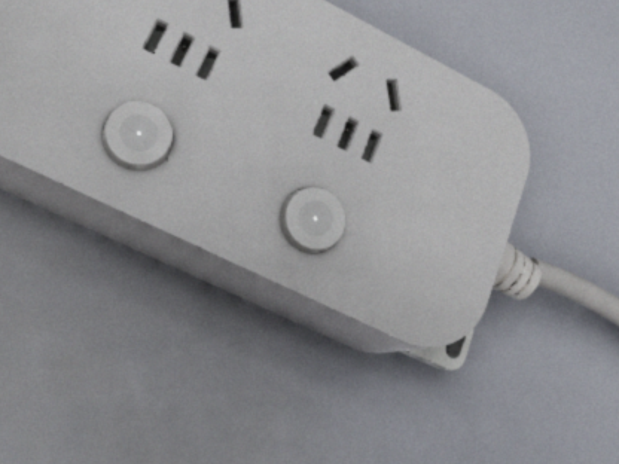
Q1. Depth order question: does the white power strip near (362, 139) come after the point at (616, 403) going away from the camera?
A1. No

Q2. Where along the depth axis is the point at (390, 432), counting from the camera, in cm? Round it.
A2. 18 centimetres

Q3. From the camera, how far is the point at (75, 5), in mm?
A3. 138 millimetres

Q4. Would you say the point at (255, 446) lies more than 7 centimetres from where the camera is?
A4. Yes

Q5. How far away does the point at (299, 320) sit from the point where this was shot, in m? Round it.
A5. 0.17 metres

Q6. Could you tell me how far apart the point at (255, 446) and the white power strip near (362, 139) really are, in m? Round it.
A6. 0.08 metres

